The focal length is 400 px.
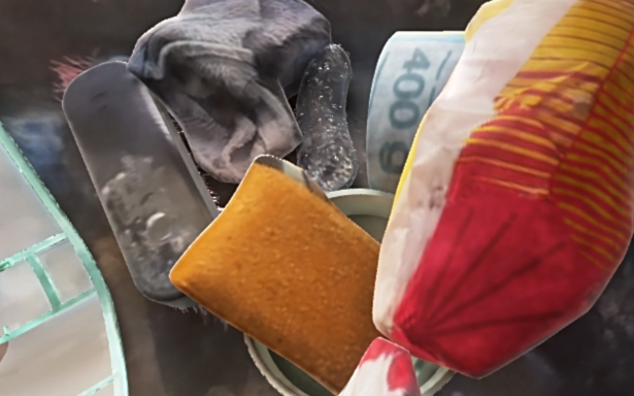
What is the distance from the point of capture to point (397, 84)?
0.22m

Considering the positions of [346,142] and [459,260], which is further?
[346,142]

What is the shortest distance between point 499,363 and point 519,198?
0.07m

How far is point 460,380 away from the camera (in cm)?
23.8

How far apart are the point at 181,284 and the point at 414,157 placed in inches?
4.71

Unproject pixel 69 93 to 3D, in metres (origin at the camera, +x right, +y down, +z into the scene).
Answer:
(-0.152, -0.064, 0.319)

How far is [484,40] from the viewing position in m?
0.20

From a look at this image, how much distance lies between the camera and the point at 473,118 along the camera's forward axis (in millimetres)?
171

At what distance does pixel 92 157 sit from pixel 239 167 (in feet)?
0.29

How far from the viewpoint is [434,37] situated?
23.2 cm

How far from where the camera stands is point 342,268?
0.21 meters

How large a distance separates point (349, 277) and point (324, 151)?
4.46 inches

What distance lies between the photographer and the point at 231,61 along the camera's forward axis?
286mm

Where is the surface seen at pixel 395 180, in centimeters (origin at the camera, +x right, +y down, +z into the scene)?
(5.0, -0.9, 23.3)

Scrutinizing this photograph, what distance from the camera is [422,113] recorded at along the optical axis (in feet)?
0.69
